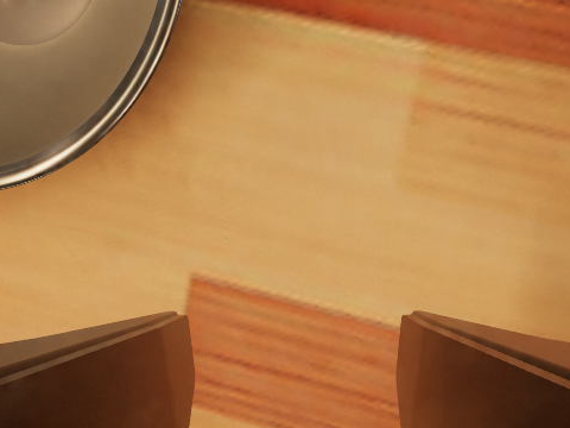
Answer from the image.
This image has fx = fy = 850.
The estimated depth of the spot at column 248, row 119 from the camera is 0.180 meters.
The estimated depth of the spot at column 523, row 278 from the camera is 0.171 meters.
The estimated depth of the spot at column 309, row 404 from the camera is 0.186 meters.
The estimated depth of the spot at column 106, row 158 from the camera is 0.189 meters.
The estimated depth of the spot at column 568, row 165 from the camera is 0.166 meters.
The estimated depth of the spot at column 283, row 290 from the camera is 0.184 meters.
